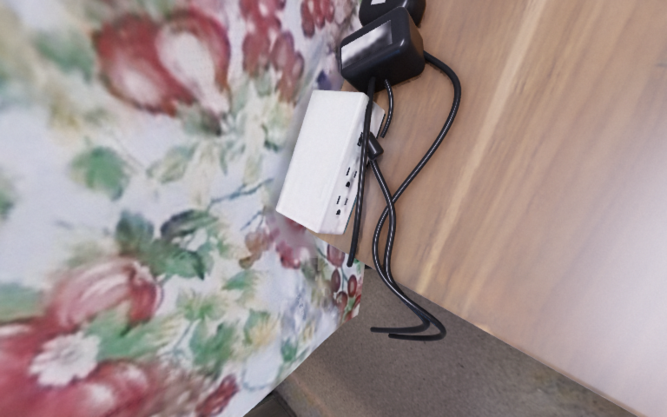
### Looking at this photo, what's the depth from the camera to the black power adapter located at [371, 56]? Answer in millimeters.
245

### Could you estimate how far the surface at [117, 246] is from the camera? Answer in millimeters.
204

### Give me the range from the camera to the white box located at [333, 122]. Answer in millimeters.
266

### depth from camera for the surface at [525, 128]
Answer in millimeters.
210

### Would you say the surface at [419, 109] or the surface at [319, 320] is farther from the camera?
surface at [319, 320]

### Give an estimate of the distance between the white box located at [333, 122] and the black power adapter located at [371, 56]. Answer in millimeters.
66

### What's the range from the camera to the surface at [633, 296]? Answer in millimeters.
167

